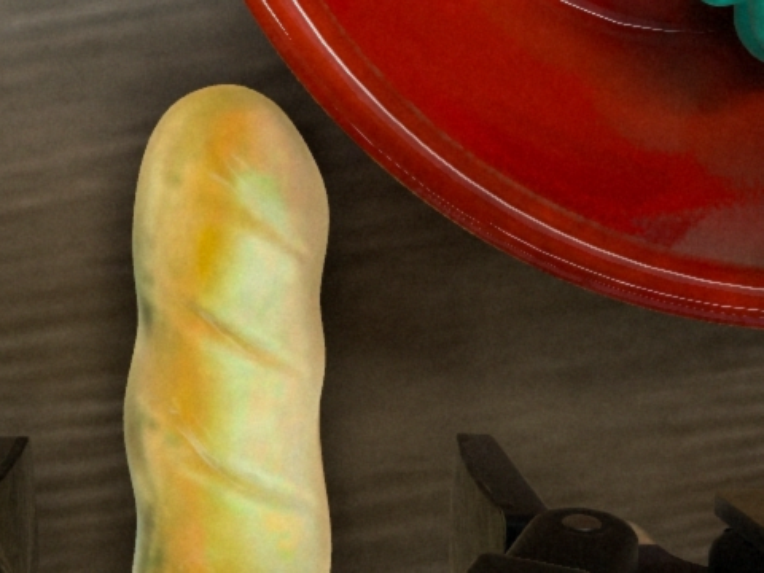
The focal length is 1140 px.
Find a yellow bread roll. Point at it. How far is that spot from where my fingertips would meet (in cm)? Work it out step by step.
Where the fingertips would meet: pixel (245, 482), depth ≈ 18.0 cm
Yellow bread roll: pixel (201, 441), depth ≈ 16.4 cm
Ahead = object depth − fingertip depth = 16.4 − 18.0 = -1.6 cm
Right of the fingertips ≈ -0.6 cm
Down from the fingertips ≈ -0.9 cm
Total distance = √(ahead² + right² + down²) = √((-1.6)² + (-0.6)² + (-0.9)²) = 1.9 cm
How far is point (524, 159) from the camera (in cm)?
14.1
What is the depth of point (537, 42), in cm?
17.0
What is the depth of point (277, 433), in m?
0.165
